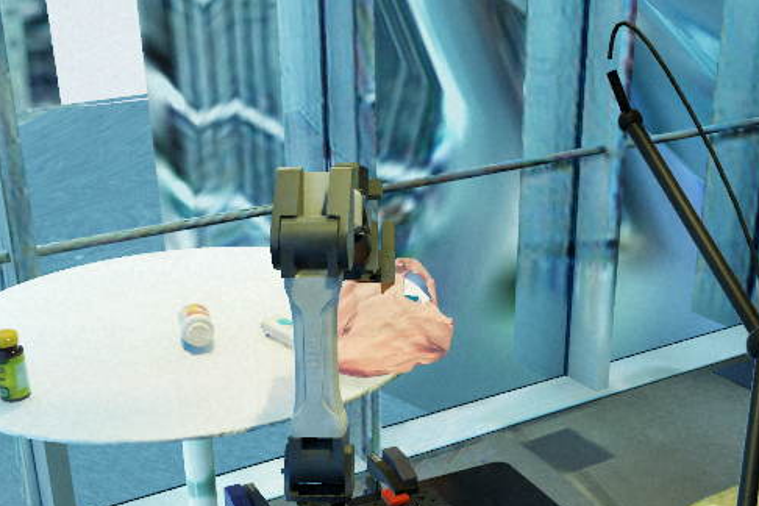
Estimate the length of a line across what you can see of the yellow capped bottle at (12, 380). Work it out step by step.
Real span: about 9.0 cm
Edge pixels: (6, 347), (17, 402)
Span in the image = sqrt((17 - 6)^2 + (402 - 347)^2) = 56 px
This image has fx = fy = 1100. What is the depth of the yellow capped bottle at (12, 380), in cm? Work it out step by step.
Distance = focal length * real span / span in the image = 1100 * 9.0 / 56 = 176.8 cm
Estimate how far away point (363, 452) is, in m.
3.63
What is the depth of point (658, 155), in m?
1.44
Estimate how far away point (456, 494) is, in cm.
156.4
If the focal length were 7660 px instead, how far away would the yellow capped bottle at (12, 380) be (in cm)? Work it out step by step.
Distance = focal length * real span / span in the image = 7660 * 9.0 / 56 = 1231.1 cm
